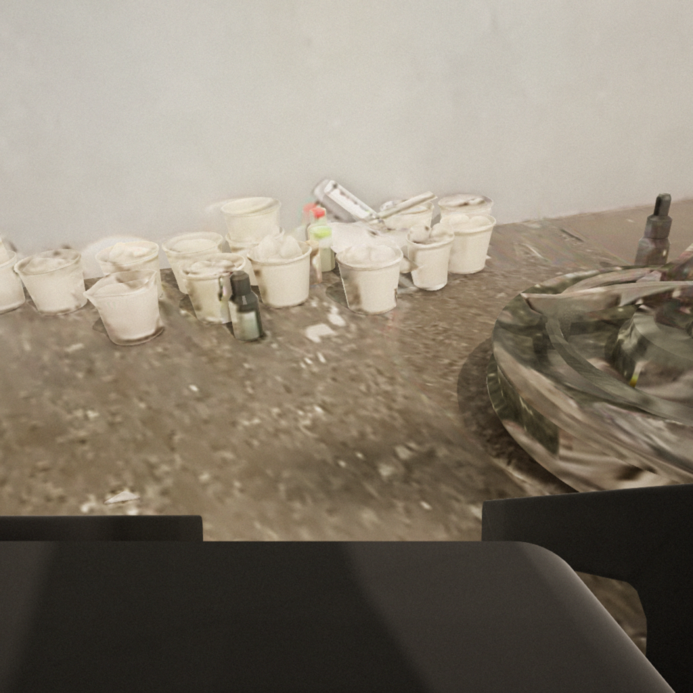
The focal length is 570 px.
Relative to the camera, the paper cup seen at column 45, row 279 sits at a depth of 53cm.
Relative to the camera, the silver tube seen at column 352, row 201 sits at a depth of 61cm.
Relative to the camera, point column 9, row 298 sits at a depth of 56cm.
